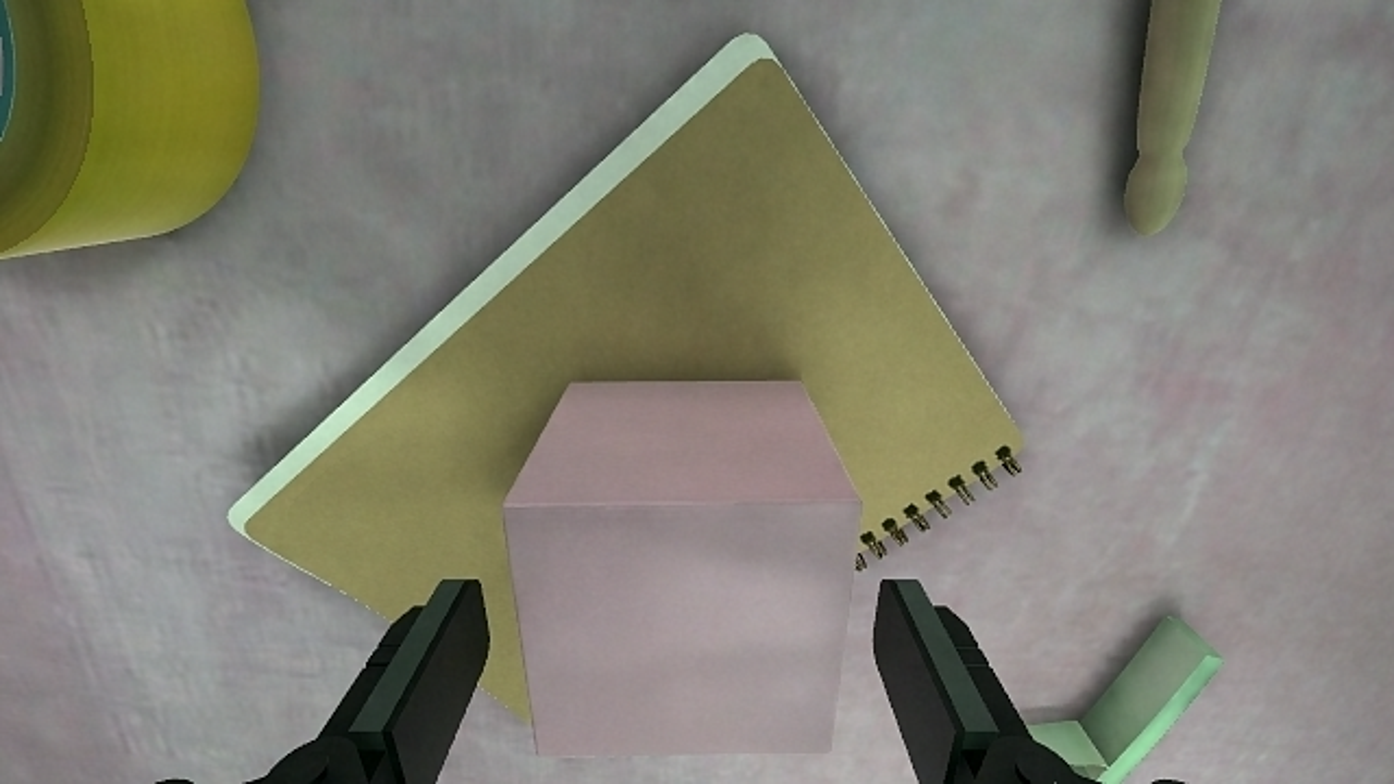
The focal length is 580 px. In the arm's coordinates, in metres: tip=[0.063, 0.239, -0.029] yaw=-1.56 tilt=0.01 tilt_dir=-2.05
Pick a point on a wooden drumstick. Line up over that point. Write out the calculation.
Wooden drumstick: at (1183, 44)
Spot straight below the gripper: (684, 472)
Offset right in the image ≈ 0.120 m
Offset up in the image ≈ 0.118 m
Image right, in the arm's axes = (cos(yaw), sin(yaw)) = (cos(-1.56), sin(-1.56)) = (0.011, -1.000)
Image up, in the arm's axes = (-sin(yaw), cos(yaw)) = (1.000, 0.011)
Move = offset right × image right + offset up × image up = 0.120 × (0.011, -1.000) + 0.118 × (1.000, 0.011) = (0.119, -0.119) m
New position = tip + move = (0.063, 0.239) + (0.119, -0.119) = (0.182, 0.120) m
Distance to move = √(0.119² + (-0.119)²) = 0.168 m
Lined up already (within 0.02 m)? 0.168 ≥ 0.02, so no
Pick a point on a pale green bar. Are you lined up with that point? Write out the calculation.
Pale green bar: at (1135, 728)
Spot straight below the gripper: (684, 472)
Offset right in the image ≈ 0.170 m
Offset up in the image ≈ -0.108 m
Image right, in the arm's axes = (cos(yaw), sin(yaw)) = (cos(-1.56), sin(-1.56)) = (0.011, -1.000)
Image up, in the arm's axes = (-sin(yaw), cos(yaw)) = (1.000, 0.011)
Move = offset right × image right + offset up × image up = 0.170 × (0.011, -1.000) + (-0.108) × (1.000, 0.011) = (-0.106, -0.171) m
New position = tip + move = (0.063, 0.239) + (-0.106, -0.171) = (-0.043, 0.068) m
Distance to move = √((-0.106)² + (-0.171)²) = 0.201 m
Lined up (within 0.02 m)? 0.201 ≥ 0.02, so no
